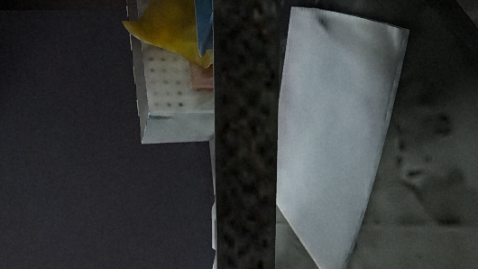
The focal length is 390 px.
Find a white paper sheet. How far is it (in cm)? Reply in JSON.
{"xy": [326, 109], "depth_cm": 29.3}
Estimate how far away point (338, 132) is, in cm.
27.9
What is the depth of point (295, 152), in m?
0.361
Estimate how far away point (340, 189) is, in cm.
28.3
